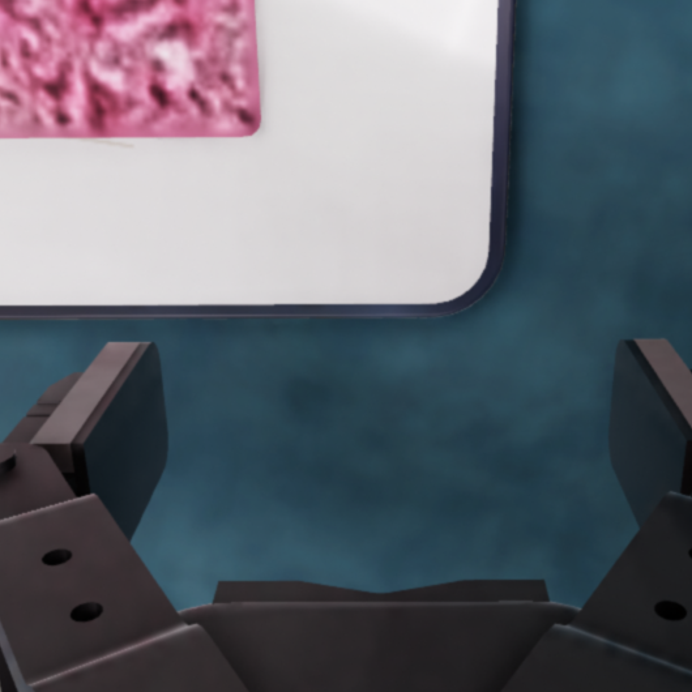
i need the depth for the spot at [392, 606]
[mm] Digits only. 85
What's the distance to the spot at [139, 332] from the camera position? [mm] Digits only. 194
How far do you reckon the spot at [367, 665] is from the spot at [43, 64]? [mm] Digits only. 129
Let me know the depth of the spot at [189, 188]. [mm] Digits only. 176
Not the pixel distance, the real one: how far is the spot at [392, 606] from the spot at [139, 332]? [mm] Digits only. 122
how far the spot at [464, 488] from the spot at [189, 188]
[mm] Digits only. 86
